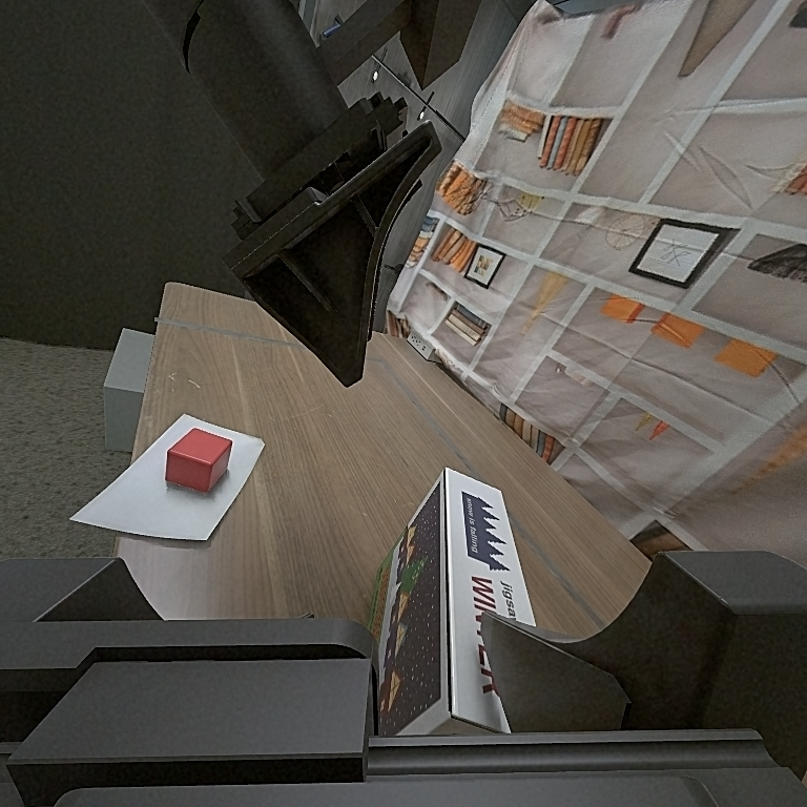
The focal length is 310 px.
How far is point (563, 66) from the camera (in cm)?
70.9
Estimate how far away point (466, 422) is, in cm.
71.1
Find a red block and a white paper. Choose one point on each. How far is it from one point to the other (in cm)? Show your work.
Red block: at (200, 472), depth ≈ 29.3 cm
White paper: at (133, 491), depth ≈ 28.2 cm
Offset in the image plane ≈ 5.6 cm
Depth offset = 29.3 − 28.2 = 1.1 cm
Straight-line distance = √(offset in the image plane² + depth offset²) = √(5.6² + 1.1²) = 5.7 cm
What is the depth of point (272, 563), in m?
0.28
